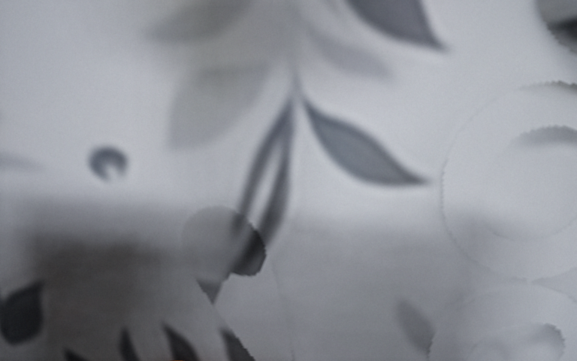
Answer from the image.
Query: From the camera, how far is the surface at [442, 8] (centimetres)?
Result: It's 12 cm away.
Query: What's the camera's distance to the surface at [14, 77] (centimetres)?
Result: 13 cm.
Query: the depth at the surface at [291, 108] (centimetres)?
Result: I'd estimate 13 cm.
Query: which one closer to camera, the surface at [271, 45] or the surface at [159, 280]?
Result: The surface at [271, 45] is nearer.
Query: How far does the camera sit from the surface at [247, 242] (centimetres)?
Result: Roughly 14 cm from the viewpoint.
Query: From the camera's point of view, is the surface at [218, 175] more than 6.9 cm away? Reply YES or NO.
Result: YES
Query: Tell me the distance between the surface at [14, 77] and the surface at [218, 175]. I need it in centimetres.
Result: Straight line: 5 cm.
